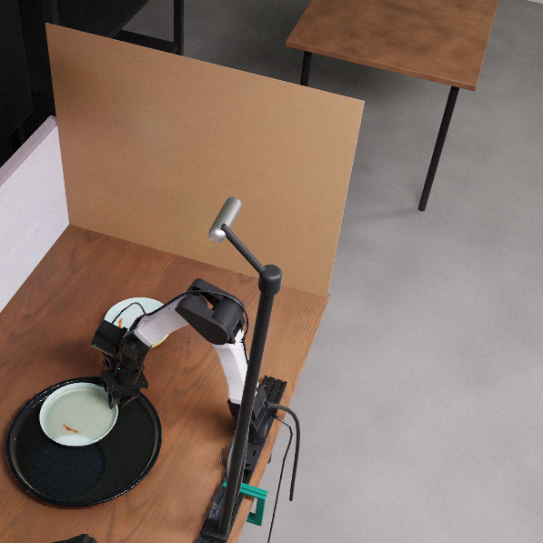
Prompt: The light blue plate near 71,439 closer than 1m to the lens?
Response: nope

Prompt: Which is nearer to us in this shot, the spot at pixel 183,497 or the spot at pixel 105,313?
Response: the spot at pixel 183,497

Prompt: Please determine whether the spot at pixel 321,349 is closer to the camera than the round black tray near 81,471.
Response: nope

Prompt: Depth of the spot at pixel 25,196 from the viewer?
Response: roughly 2.2m

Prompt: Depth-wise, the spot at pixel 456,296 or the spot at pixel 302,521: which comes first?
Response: the spot at pixel 302,521

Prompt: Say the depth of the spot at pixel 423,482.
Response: roughly 2.8m

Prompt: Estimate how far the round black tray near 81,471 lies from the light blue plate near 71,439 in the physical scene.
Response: roughly 0.1m

